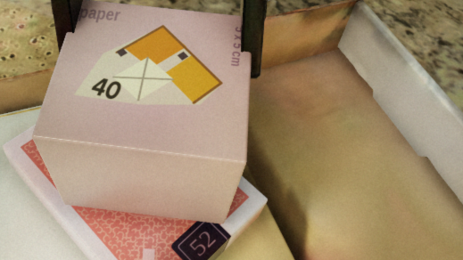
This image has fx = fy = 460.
The real width of the pale pink box seen at column 135, row 128 is roughly 6.1 centimetres.
